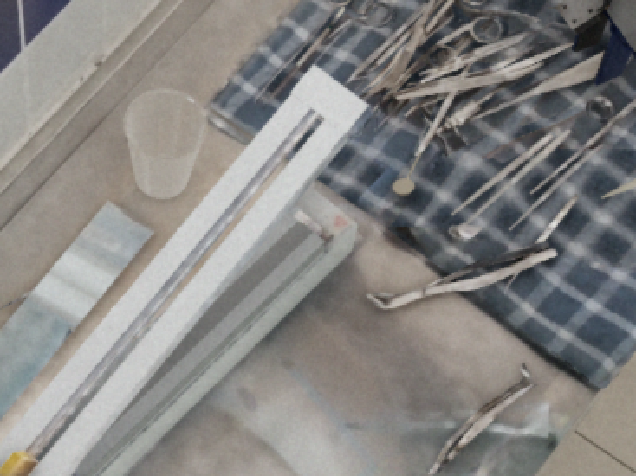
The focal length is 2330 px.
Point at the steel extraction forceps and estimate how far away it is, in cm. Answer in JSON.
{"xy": [529, 260], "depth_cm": 199.5}
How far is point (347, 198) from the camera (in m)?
2.026
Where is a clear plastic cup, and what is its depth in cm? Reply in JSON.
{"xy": [163, 156], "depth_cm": 203.8}
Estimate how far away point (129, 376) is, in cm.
177.4
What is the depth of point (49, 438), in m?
1.776
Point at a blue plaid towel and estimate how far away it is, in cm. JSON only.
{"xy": [579, 291], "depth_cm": 199.4}
